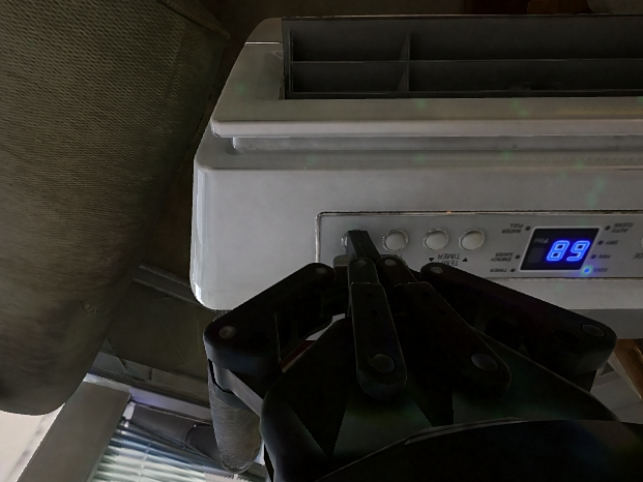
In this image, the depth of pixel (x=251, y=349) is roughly 80 mm.
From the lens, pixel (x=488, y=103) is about 181 mm away.
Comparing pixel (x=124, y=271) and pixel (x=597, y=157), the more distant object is pixel (x=124, y=271).
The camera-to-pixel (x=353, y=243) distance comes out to 152 mm.
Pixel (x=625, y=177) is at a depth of 180 mm.
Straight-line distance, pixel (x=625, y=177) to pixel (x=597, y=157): 17 mm.
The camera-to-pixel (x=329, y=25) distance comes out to 191 mm.
